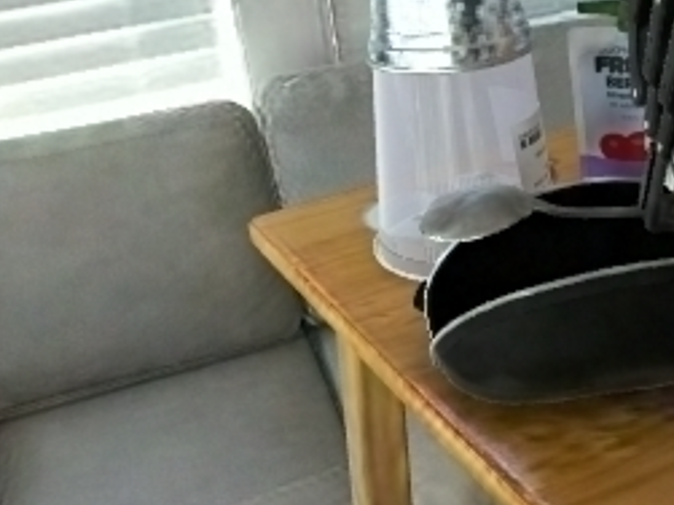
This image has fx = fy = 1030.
From the lens, the silver spoon at x=463, y=210 is about 0.434 meters away.
Out of the point at x=439, y=57 and the point at x=490, y=382, closest to the camera is the point at x=490, y=382.
Looking at the point at x=613, y=6 and the point at x=570, y=248, the camera sits closer to the point at x=570, y=248.
The 3D distance between the silver spoon at x=463, y=210 and the point at x=570, y=248 comes to 0.103 meters.
The point at x=616, y=253 has a depth from the camera of 0.513 meters.
In the comparison between the point at x=328, y=226 and the point at x=425, y=20, the closer to the camera is the point at x=425, y=20.
